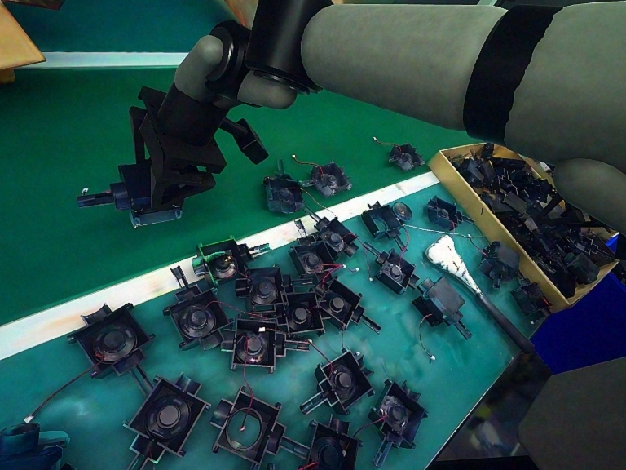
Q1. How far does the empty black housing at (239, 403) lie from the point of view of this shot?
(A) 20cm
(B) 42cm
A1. B

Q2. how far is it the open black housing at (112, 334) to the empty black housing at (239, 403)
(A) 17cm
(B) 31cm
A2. A

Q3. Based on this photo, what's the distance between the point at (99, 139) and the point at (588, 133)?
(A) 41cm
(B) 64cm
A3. B

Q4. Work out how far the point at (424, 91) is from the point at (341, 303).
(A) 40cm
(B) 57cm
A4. A

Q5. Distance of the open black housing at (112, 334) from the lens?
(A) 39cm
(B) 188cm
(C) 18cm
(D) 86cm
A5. A

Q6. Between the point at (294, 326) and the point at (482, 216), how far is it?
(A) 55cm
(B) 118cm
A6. A

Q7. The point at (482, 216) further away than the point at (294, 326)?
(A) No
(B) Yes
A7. B

